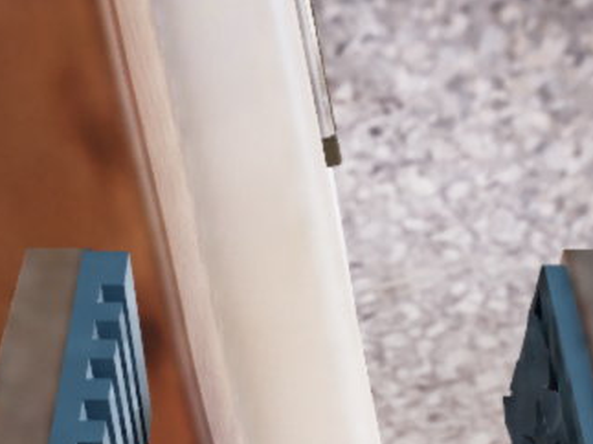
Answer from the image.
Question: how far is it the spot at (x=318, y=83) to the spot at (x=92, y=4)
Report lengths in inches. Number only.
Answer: 3

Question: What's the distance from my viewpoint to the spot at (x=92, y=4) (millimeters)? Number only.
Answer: 150

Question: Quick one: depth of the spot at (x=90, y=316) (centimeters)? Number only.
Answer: 9

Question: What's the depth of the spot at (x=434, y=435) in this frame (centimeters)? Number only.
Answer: 117

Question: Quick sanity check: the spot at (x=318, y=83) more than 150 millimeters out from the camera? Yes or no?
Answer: Yes.

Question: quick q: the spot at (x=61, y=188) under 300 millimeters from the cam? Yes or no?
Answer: Yes.

